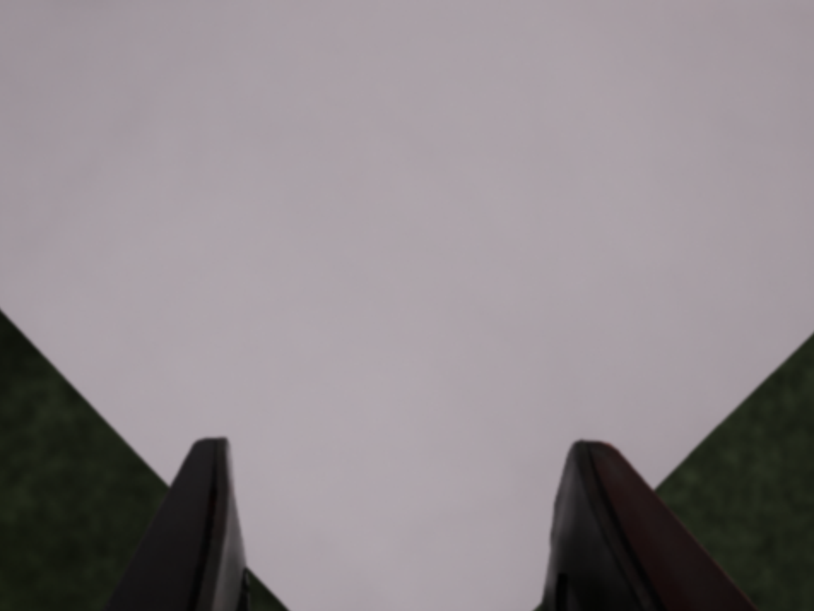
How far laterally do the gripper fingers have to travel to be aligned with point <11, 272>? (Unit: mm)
left by 104 millimeters

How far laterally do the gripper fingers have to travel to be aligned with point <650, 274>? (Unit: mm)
right by 116 millimeters

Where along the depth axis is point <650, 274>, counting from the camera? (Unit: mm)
371 millimeters

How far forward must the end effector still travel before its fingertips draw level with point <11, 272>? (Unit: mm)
194 millimeters

